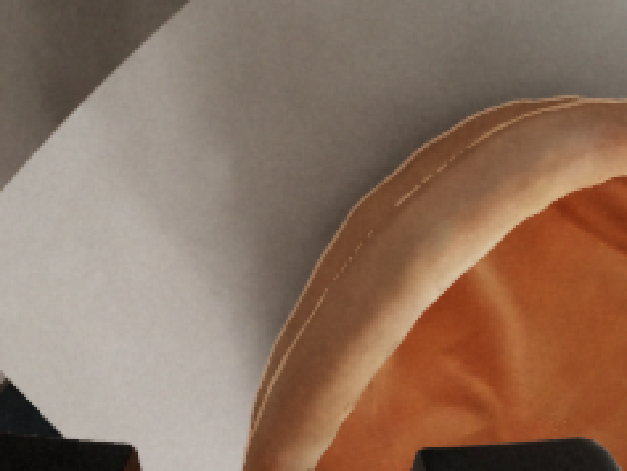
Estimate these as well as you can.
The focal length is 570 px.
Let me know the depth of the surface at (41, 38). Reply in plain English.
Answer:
Estimated at 885 millimeters.
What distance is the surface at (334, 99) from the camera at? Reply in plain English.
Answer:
About 176 millimeters from the camera.
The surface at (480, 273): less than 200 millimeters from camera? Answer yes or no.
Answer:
Yes.
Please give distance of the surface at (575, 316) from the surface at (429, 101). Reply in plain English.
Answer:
About 87 millimeters apart.
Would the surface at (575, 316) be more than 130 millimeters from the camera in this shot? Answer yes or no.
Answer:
Yes.
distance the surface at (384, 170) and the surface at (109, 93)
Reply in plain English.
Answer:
The distance is about 93 millimeters.
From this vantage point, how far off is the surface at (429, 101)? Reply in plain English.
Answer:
Approximately 175 millimeters.
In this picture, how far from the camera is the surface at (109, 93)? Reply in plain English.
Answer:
Its depth is about 176 millimeters.
